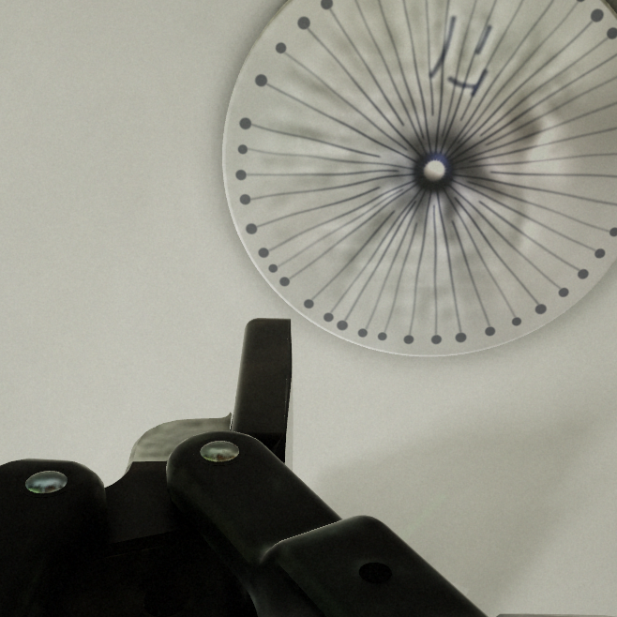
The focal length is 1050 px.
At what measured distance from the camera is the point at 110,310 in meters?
0.279

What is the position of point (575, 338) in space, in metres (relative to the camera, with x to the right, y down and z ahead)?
(0.071, 0.008, 0.281)

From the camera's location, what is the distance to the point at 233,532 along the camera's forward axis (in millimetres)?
103

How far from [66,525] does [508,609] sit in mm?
240

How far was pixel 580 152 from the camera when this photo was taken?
25.2 cm

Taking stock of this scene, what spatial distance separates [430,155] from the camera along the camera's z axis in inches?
9.93

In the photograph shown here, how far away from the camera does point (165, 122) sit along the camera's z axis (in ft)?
0.847

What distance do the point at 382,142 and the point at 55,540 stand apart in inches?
6.57

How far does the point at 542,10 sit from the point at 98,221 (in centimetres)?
11.9

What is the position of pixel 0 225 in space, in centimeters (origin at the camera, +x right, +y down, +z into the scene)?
(-7.9, -2.1, 27.0)

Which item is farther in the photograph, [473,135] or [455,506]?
[455,506]

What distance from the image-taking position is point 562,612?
31.8 centimetres

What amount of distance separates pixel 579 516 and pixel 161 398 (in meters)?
0.124

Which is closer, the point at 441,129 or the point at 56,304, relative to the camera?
the point at 441,129

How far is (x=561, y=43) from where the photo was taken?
24.1 cm

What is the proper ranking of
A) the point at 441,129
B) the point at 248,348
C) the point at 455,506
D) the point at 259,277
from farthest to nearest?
the point at 455,506 → the point at 259,277 → the point at 441,129 → the point at 248,348

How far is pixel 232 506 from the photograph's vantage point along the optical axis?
106 millimetres
